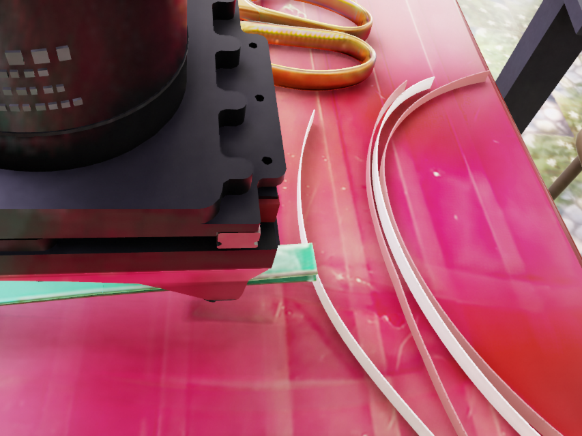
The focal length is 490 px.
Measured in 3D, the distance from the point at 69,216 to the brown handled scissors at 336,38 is 26 cm.
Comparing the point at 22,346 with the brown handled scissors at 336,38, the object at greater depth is the brown handled scissors at 336,38.
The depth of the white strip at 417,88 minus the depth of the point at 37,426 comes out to 13 cm.
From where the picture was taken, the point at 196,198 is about 10 cm away.
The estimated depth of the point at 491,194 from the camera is 27 cm.
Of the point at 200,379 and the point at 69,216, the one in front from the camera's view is the point at 69,216.
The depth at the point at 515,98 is 53 cm.
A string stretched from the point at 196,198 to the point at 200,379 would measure 12 cm.
